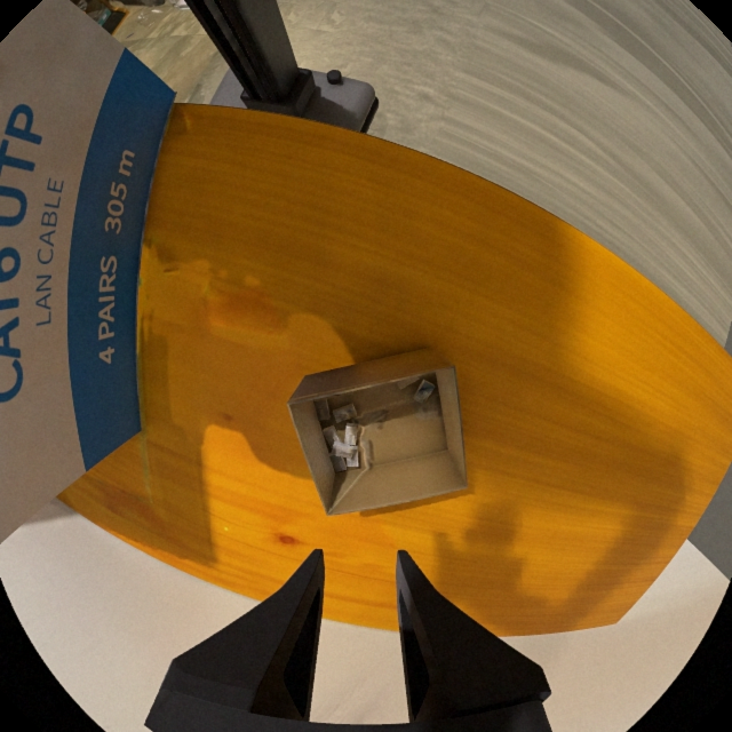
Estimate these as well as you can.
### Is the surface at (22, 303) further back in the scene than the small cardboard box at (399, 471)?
No.

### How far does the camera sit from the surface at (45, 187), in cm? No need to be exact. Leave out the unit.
14

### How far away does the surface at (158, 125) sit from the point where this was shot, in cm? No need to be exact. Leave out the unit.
25

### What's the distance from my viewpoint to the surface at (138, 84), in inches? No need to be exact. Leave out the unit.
7

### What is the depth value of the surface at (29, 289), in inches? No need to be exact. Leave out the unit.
6

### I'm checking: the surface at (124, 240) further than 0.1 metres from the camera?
Yes.

